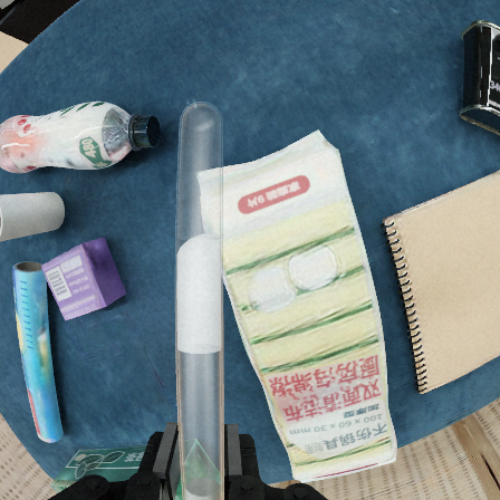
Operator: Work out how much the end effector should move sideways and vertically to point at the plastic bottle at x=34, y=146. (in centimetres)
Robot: 18.3 to the left, 17.8 up
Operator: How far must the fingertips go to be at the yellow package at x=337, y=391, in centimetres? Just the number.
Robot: 15.3
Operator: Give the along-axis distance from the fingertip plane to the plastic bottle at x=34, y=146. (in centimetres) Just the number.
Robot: 15.7
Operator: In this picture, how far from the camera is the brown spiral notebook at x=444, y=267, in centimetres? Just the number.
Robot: 24.9
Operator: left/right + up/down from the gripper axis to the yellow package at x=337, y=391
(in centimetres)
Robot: 10.5 to the right, 4.0 down
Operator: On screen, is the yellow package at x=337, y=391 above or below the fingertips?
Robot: above
